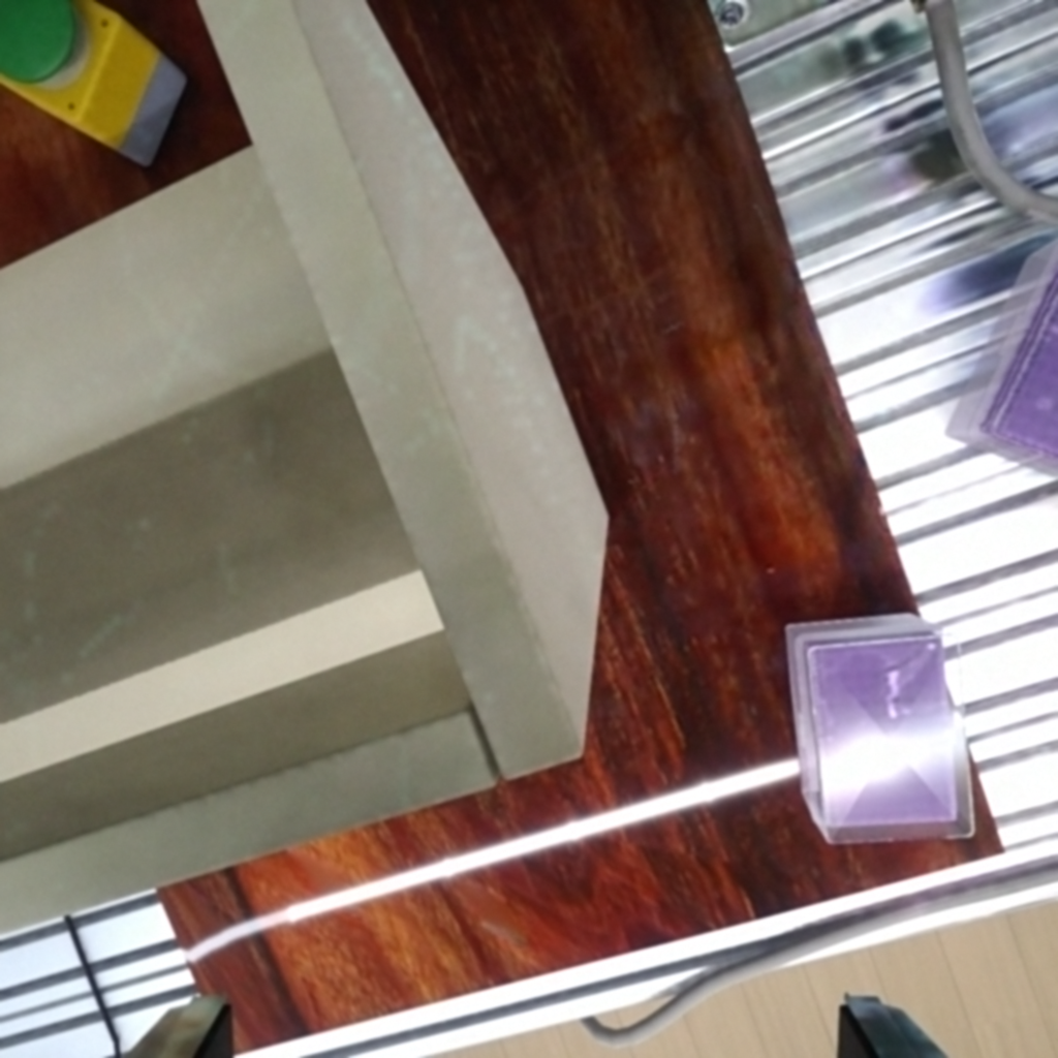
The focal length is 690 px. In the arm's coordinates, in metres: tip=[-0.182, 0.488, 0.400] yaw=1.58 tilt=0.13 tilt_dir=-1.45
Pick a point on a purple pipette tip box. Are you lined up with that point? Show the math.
Purple pipette tip box: at (883, 763)
Spot straight below the gripper: (595, 590)
Gap right in the image ≈ 0.172 m
Gap up in the image ≈ -0.089 m
Image right, in the arm's axes = (cos(yaw), sin(yaw)) = (cos(1.58), sin(1.58)) = (-0.009, 1.000)
Image up, in the arm's axes = (-sin(yaw), cos(yaw)) = (-1.000, -0.009)
Move = gap right * image right + gap up * image up = 0.172 * (-0.009, 1.000) + (-0.089) * (-1.000, -0.009) = (0.087, 0.173) m
Target = tip + move = (-0.182, 0.488) + (0.087, 0.173) = (-0.095, 0.661) m
Distance to move = sqrt(0.087^2 + 0.173^2) = 0.194 m
Lined up (within 0.02 m)? 0.194 >= 0.02, so no
